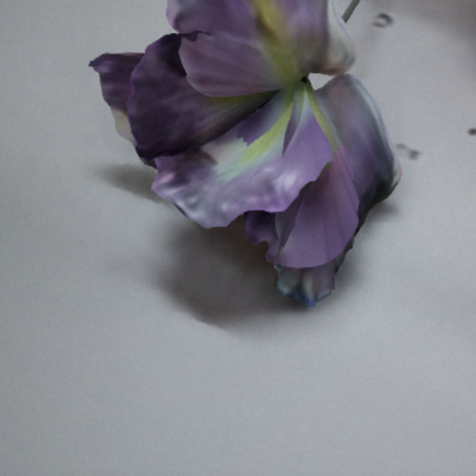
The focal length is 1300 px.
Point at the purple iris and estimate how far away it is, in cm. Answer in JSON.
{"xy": [244, 21], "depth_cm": 40.3}
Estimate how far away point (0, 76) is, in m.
0.525
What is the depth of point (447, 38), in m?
0.576
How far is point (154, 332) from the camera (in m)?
0.419
